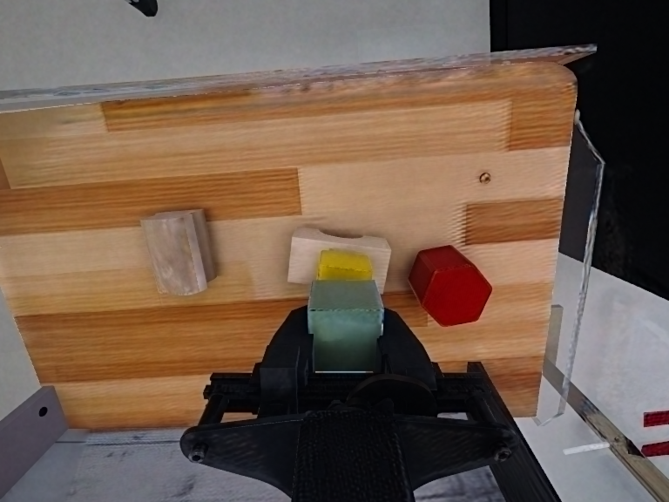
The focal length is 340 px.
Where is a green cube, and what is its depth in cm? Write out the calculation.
Position in the image: (339, 348)
Edge pixels: (345, 279), (345, 371)
Span in pixels = 371 - 279 = 92 px
True span ~ 4.0 cm
Depth = focal length * true span / span in pixels = 340 * 4.0 / 92 = 14.8 cm
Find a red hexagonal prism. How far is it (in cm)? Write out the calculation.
Position in the image: (451, 288)
Edge pixels: (417, 255), (479, 317)
Span in pixels = sqrt((479 - 417)**2 + (317 - 255)**2) = 88 px
True span ~ 5.4 cm
Depth = focal length * true span / span in pixels = 340 * 5.4 / 88 = 20.9 cm
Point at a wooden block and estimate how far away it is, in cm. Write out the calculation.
Position in the image: (184, 275)
Edge pixels: (171, 211), (187, 295)
Span in pixels = sqrt((187 - 171)**2 + (295 - 211)**2) = 86 px
True span ~ 5.4 cm
Depth = focal length * true span / span in pixels = 340 * 5.4 / 86 = 21.3 cm
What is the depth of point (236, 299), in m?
0.248
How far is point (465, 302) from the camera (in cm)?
20.2
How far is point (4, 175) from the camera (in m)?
0.224
